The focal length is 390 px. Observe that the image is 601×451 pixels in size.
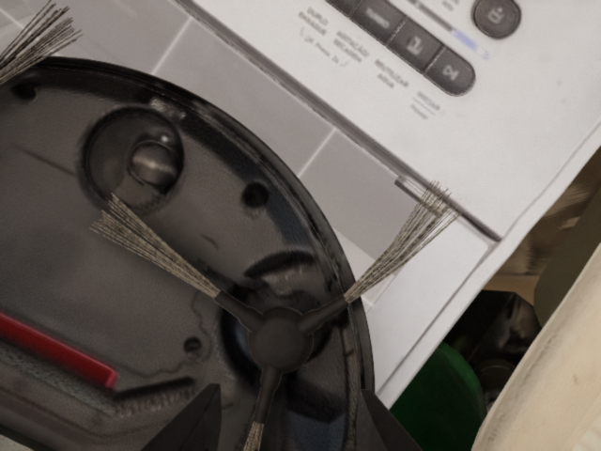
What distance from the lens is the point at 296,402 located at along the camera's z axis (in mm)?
159

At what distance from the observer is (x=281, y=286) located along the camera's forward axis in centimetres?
16.6

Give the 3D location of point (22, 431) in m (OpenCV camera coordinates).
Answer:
(-0.113, 0.084, 0.159)

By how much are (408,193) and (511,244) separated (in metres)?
0.066

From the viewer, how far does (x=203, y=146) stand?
6.40 inches

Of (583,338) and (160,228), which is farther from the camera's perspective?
(583,338)

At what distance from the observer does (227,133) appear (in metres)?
0.171

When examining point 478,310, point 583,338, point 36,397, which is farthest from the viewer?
point 478,310

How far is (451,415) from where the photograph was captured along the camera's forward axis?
57.0cm

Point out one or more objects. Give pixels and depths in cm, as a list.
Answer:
- washing machine button (448, 63): 22.0 cm
- black side brush (272, 331): 15.0 cm

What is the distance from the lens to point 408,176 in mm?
231

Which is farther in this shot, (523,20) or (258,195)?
(523,20)

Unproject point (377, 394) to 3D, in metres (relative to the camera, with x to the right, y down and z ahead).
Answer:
(0.045, 0.098, 0.228)

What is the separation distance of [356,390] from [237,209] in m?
0.092

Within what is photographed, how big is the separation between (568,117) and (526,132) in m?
0.024

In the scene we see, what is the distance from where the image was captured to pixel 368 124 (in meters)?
0.228

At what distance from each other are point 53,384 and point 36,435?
21 mm

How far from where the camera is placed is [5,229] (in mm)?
161
